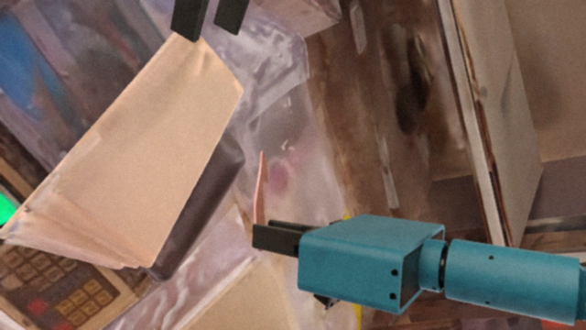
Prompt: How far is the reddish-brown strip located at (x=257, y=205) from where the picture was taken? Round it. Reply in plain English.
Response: The camera is 18 inches from the reddish-brown strip located at (x=257, y=205).

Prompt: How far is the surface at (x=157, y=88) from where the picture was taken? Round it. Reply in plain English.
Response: The camera is 17 inches from the surface at (x=157, y=88).

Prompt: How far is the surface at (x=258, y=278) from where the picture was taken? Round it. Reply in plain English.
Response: The camera is 29 inches from the surface at (x=258, y=278).

